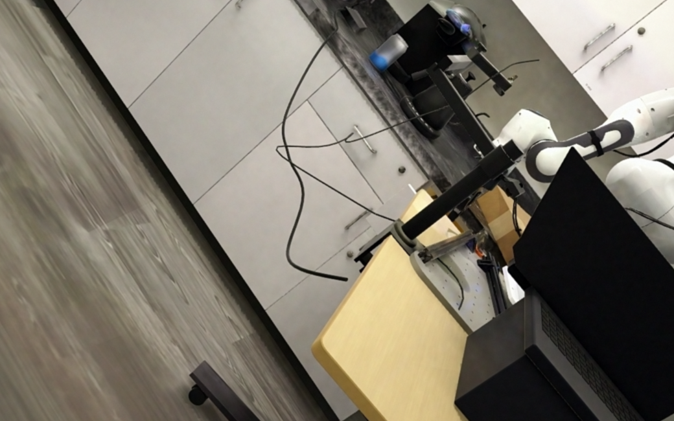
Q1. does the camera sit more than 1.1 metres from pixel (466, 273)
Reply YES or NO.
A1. YES.

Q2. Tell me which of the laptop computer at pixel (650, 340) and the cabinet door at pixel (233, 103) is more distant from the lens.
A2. The cabinet door.

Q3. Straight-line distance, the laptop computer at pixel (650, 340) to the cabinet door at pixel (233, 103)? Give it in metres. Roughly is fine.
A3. Around 1.5 metres.

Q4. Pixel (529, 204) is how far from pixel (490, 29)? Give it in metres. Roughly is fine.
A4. Around 0.7 metres.

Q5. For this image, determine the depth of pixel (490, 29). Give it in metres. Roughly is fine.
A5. Around 2.5 metres.

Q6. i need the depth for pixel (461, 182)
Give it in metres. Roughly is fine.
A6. Around 1.2 metres.

